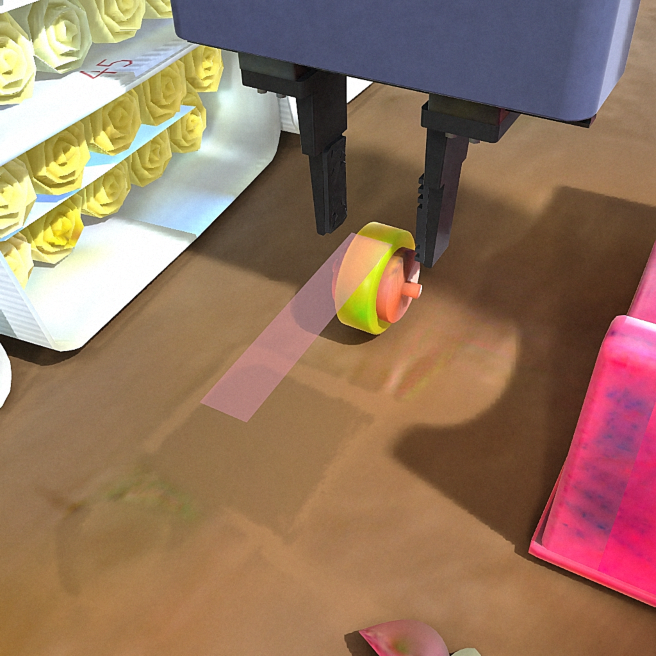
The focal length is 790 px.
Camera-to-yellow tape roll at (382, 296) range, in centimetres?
About 30.8 cm from the camera.
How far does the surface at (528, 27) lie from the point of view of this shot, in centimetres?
Approximately 21.3 cm.
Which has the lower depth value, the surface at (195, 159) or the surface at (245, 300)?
The nearer one is the surface at (245, 300).
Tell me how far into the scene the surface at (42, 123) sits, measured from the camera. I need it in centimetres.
Somewhere near 29.1 cm.
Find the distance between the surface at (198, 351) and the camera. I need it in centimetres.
It's roughly 33.2 cm from the lens.
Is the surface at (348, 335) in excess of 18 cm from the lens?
Yes.
